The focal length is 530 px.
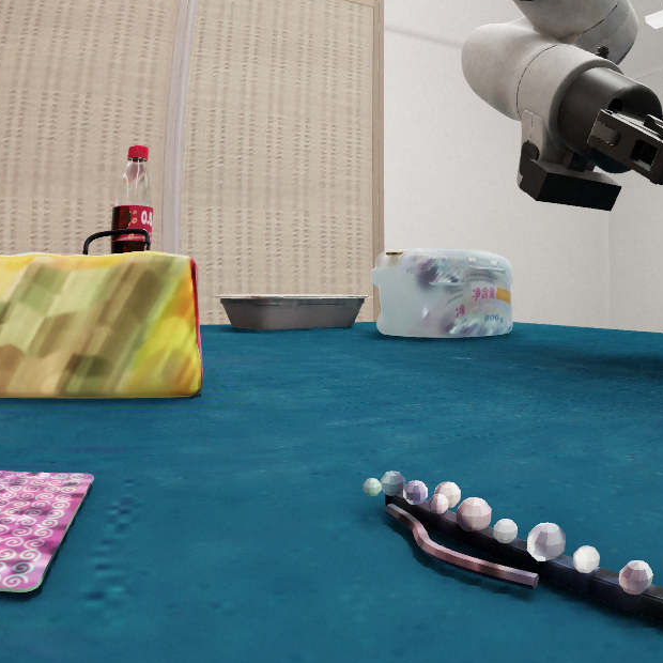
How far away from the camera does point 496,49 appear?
1.325 ft

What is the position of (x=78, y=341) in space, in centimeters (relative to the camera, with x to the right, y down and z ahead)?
(-11.3, 0.6, 21.8)

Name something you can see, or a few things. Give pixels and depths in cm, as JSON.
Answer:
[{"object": "white plastic tub", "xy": [407, 291], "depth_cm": 53.6}, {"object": "beaded strip", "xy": [650, 602], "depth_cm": 5.7}, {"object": "shallow food container", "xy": [327, 317], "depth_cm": 69.2}]

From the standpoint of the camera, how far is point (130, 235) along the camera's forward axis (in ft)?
2.118

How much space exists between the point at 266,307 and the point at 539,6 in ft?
1.444

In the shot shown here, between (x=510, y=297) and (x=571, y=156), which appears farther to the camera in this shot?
(x=510, y=297)

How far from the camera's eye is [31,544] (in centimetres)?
8.2

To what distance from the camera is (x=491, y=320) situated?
0.550m

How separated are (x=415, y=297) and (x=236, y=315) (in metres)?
0.255

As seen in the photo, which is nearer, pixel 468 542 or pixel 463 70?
pixel 468 542

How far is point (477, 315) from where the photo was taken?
0.539 metres

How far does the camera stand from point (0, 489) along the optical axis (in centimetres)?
10.5

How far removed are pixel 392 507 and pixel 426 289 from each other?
1.458ft

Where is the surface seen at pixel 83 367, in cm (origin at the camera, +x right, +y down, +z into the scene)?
(-11.1, 1.7, 21.9)

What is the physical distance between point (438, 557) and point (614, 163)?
0.356 meters

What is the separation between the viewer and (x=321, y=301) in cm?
67.3

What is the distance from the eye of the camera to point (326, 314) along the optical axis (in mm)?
690

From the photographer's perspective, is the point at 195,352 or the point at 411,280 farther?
the point at 411,280
